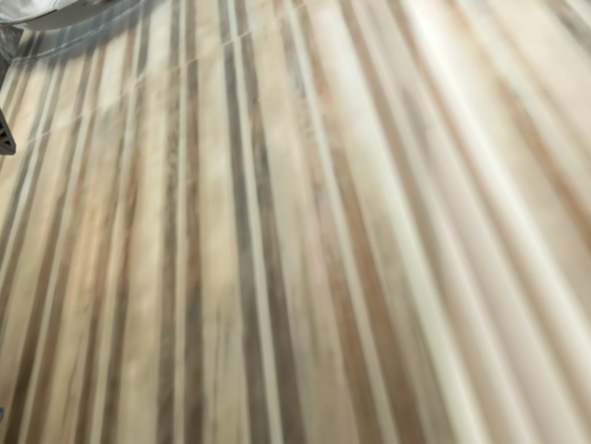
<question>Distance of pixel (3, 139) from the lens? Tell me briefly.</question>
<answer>6.9 inches, roughly.</answer>
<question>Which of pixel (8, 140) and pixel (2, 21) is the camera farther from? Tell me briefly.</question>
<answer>Pixel (2, 21) is further away.</answer>
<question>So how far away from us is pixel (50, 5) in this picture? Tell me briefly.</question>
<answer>29.1 inches or so.</answer>
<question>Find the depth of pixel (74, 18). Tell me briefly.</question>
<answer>That's 24.6 inches.</answer>
